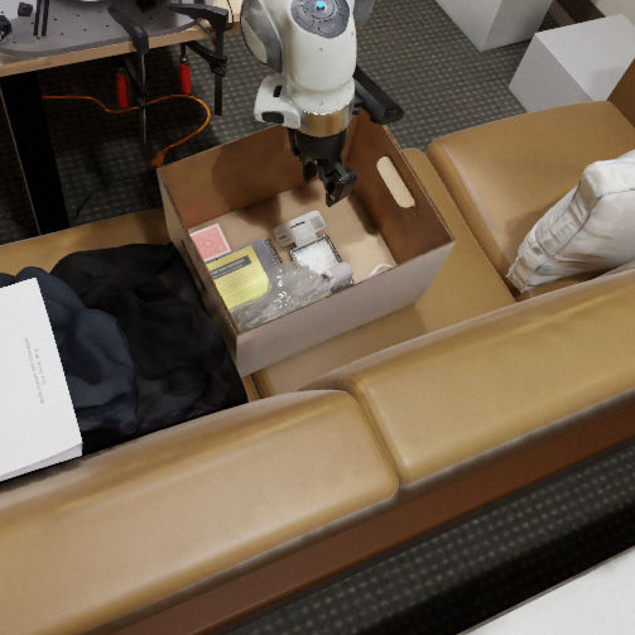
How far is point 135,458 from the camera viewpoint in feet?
2.649

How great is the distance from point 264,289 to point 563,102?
4.757 feet

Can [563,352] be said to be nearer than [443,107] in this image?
Yes

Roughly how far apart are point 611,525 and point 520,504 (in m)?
0.224

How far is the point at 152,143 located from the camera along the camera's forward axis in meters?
2.118

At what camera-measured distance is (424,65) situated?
2.485 meters

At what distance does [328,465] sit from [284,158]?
0.681 meters

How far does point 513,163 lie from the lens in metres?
1.616

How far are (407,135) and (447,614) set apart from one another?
55.96 inches

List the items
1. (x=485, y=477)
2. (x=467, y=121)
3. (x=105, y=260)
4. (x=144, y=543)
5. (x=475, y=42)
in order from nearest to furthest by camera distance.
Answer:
(x=144, y=543) < (x=105, y=260) < (x=485, y=477) < (x=467, y=121) < (x=475, y=42)

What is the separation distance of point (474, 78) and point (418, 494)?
1.679 metres

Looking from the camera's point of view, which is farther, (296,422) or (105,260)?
(105,260)

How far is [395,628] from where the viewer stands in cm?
155.3

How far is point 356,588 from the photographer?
5.182 feet

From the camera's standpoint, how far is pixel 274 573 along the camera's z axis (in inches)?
50.13

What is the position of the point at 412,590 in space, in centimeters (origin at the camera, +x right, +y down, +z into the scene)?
(20.7, 59.6, 159.7)

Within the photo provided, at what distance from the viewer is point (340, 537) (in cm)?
132.4

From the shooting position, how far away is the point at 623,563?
39.18 inches

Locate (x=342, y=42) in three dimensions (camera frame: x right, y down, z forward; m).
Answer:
(0.029, -0.317, 0.812)

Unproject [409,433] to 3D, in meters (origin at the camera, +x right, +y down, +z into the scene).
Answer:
(0.107, 0.135, 0.844)

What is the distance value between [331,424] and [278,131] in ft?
1.930

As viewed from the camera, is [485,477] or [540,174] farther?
[540,174]

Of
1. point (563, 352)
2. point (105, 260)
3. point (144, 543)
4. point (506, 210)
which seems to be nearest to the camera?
point (144, 543)
